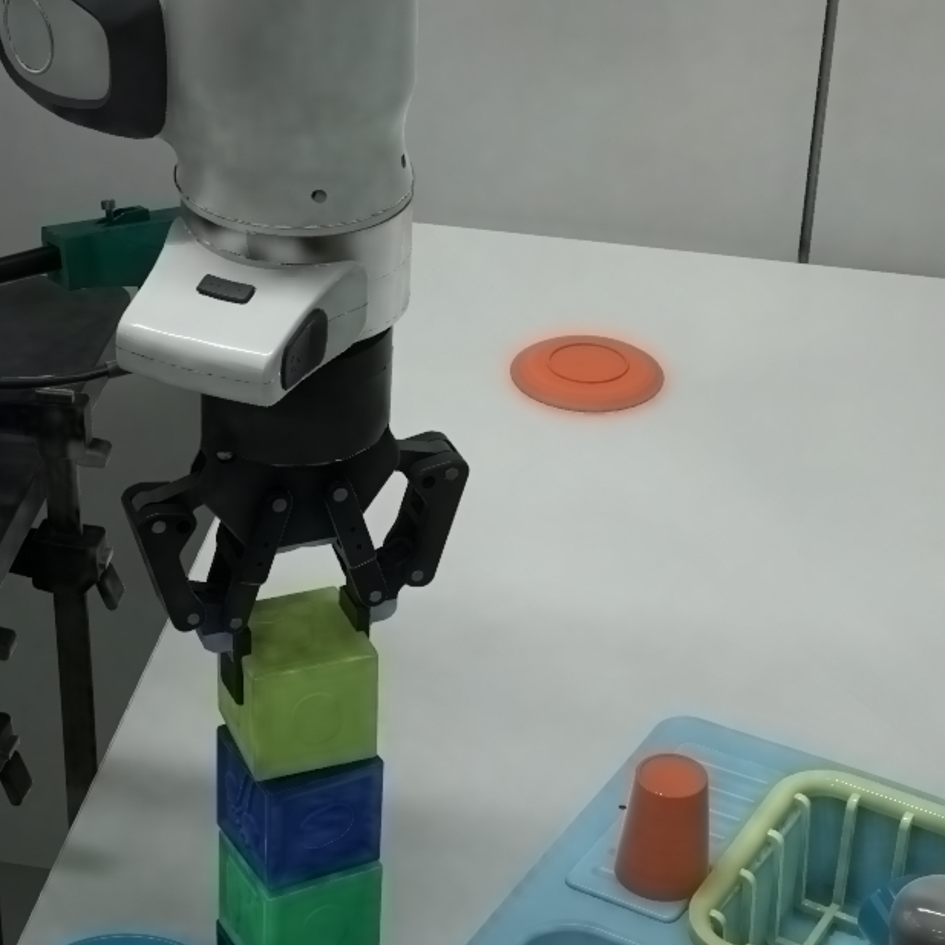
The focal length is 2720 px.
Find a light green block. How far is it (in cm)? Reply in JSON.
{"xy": [334, 694], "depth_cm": 110.8}
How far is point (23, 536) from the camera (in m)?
1.41
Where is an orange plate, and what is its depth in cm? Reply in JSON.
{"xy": [633, 380], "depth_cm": 171.9}
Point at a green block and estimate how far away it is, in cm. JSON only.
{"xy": [308, 916], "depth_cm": 116.3}
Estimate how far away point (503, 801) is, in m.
1.38
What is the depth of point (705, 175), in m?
1.86
